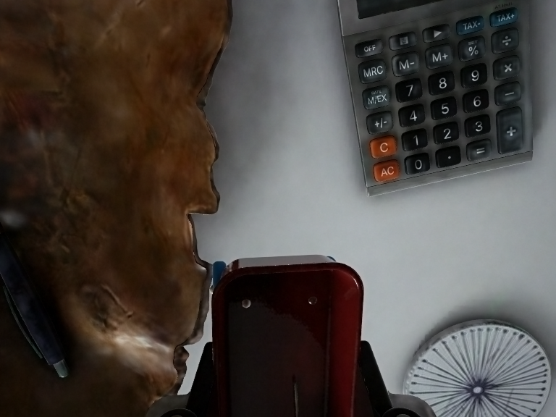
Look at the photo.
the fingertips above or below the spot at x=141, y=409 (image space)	above
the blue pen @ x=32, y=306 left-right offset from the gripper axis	14 centimeters left
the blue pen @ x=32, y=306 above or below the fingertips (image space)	above
